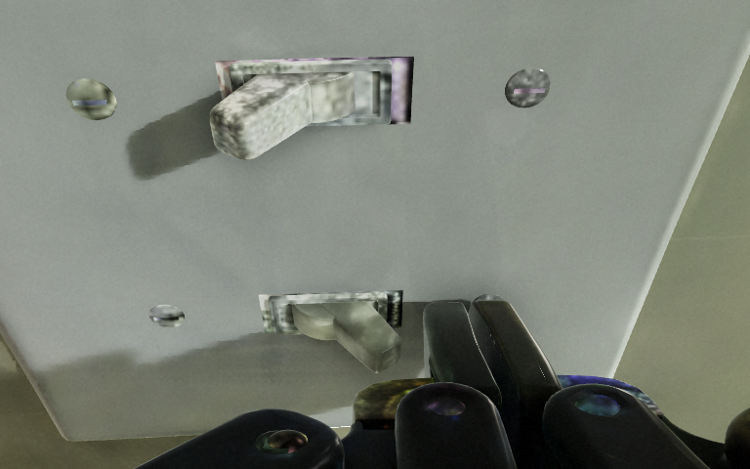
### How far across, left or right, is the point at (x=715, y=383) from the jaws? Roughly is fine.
About 6 cm right, I think.

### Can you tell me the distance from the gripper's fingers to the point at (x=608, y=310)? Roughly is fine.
3 cm in a straight line.

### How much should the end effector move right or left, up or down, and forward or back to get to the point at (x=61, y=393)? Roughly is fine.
To get to the point at (x=61, y=393): 8 cm left, 1 cm down and 1 cm forward.

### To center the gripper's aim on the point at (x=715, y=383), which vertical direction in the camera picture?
It's down.

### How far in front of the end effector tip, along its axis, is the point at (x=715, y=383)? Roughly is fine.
Approx. 3 cm.

